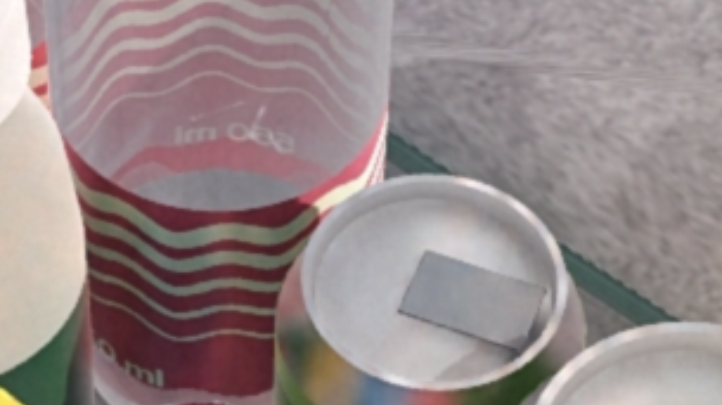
> At what distance from the camera does the surface at (607, 24) appear (inches)? Answer in a sentence.
The camera sees the surface at (607, 24) at a depth of 48.3in.
> From where this photo was taken, how far away is the surface at (588, 216) (inches)? Answer in a sentence.
The surface at (588, 216) is at a depth of 46.0in.
> If I drew a straight line from the surface at (157, 287) to the surface at (384, 301), how long would it be (inches)? Answer in a sentence.
distance from the surface at (157, 287) to the surface at (384, 301) is roughly 2.8in
> I need to know: is the surface at (384, 301) nearer the camera than the surface at (699, 174) is?
Yes.
> how far away is the surface at (607, 58) from the surface at (607, 24)
(Unit: inches) Answer in a sentence.
A straight line from the surface at (607, 24) to the surface at (607, 58) would be 0.7in long.
